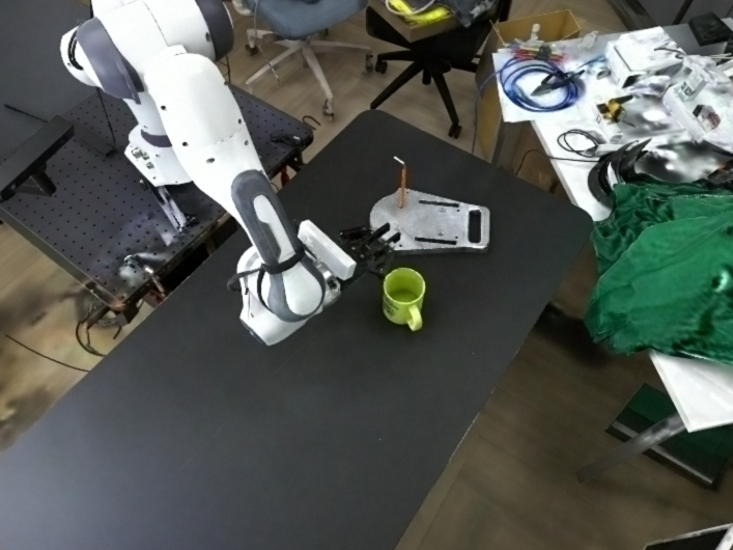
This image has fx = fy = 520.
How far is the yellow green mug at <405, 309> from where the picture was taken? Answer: Approximately 1.07 m
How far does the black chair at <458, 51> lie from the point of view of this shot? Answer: Approximately 2.14 m
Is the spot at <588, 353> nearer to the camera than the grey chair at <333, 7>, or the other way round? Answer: The spot at <588, 353>
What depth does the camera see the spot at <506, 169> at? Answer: Approximately 2.21 m
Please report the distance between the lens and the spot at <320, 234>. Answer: Approximately 0.95 m
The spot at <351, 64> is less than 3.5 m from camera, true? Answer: Yep
